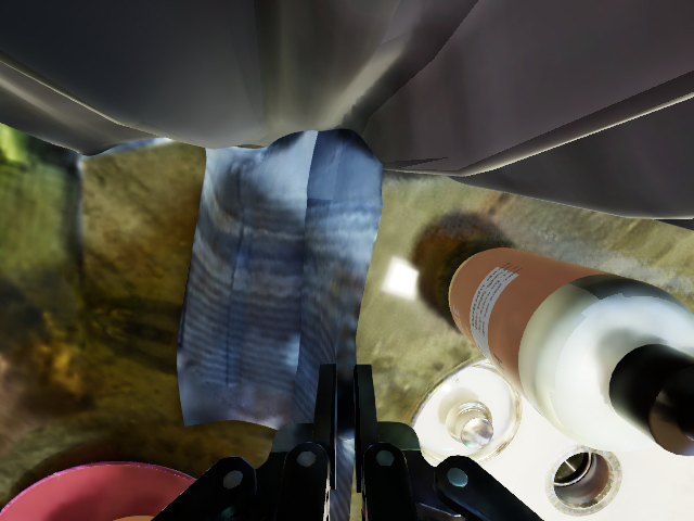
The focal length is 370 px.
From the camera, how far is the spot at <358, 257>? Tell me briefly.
That's 157 millimeters.
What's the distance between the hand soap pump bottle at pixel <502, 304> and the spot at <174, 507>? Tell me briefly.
About 144 millimeters apart.
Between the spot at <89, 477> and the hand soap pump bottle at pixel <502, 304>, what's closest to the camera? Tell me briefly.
That's the hand soap pump bottle at pixel <502, 304>.
